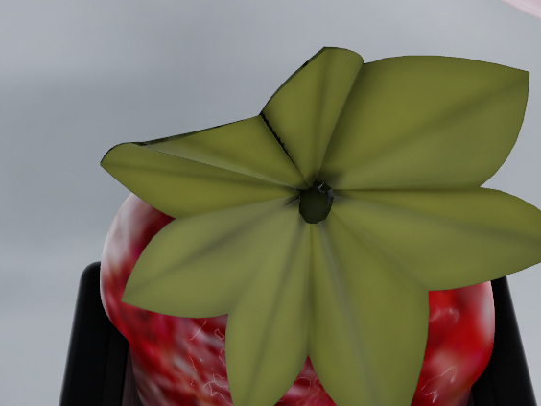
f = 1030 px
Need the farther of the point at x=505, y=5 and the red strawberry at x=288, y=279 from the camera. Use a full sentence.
Ranking the point at x=505, y=5 and the red strawberry at x=288, y=279 by depth, the farther comes out as the point at x=505, y=5.
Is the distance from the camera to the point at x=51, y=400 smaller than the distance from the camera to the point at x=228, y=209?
No.
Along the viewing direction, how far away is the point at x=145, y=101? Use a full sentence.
The camera sees the point at x=145, y=101 at a depth of 211 mm.
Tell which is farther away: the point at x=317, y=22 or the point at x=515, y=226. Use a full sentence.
Of the point at x=317, y=22 and the point at x=515, y=226, the one farther from the camera is the point at x=317, y=22.
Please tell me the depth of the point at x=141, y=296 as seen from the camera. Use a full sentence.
The point at x=141, y=296 appears at a camera distance of 87 mm.
